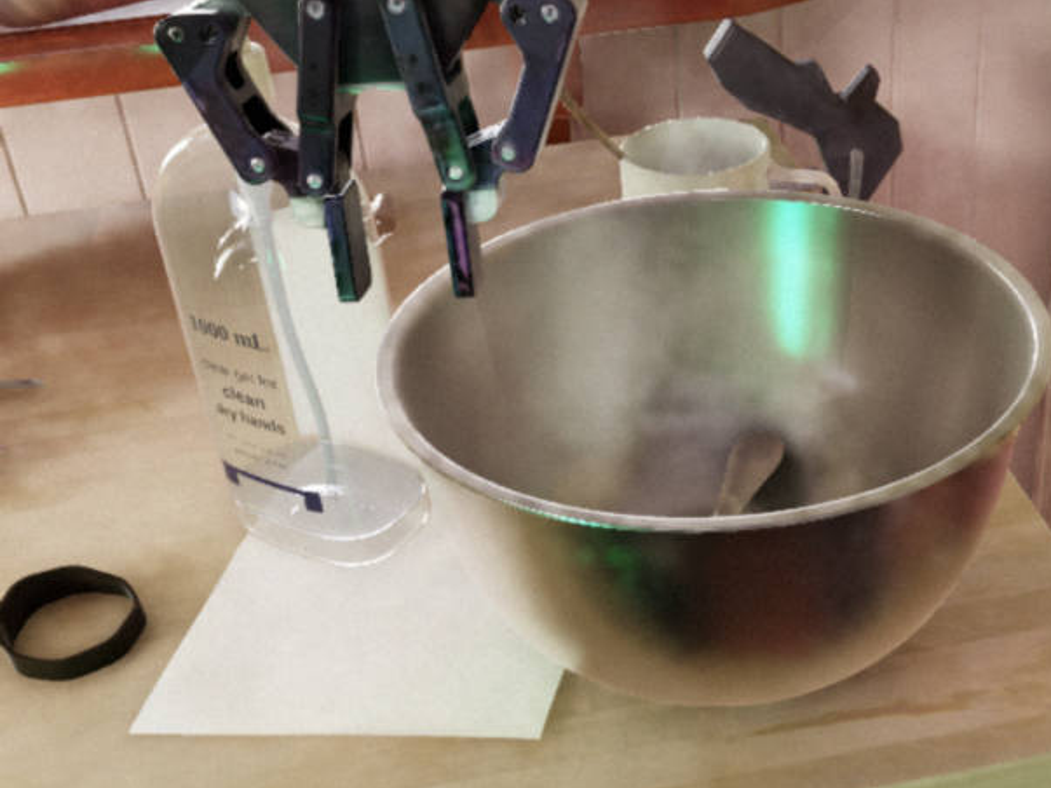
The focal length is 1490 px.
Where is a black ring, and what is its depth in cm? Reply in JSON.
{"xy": [37, 588], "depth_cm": 66.3}
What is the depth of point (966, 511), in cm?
52.3
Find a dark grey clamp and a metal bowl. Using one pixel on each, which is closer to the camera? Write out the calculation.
Dark grey clamp: at (844, 133), depth ≈ 98.0 cm
Metal bowl: at (663, 363), depth ≈ 70.6 cm
Depths: 70.6 < 98.0
Answer: metal bowl
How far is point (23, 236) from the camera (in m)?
1.01
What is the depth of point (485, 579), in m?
0.55
